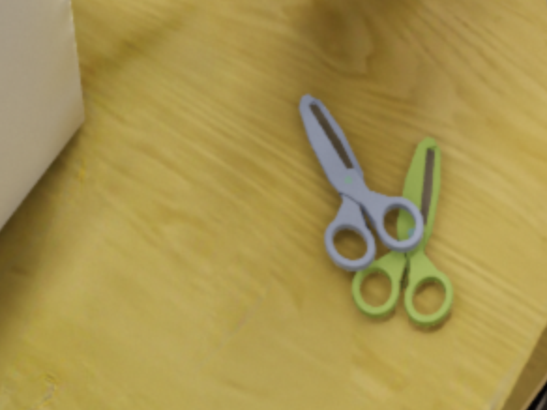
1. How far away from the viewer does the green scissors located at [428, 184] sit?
Roughly 202 centimeters
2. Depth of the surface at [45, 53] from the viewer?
Roughly 191 centimeters
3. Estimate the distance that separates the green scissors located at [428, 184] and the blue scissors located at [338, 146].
Roughly 6 centimeters
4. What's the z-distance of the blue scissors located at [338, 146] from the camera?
Roughly 203 centimeters
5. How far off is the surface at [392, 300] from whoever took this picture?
Roughly 198 centimeters
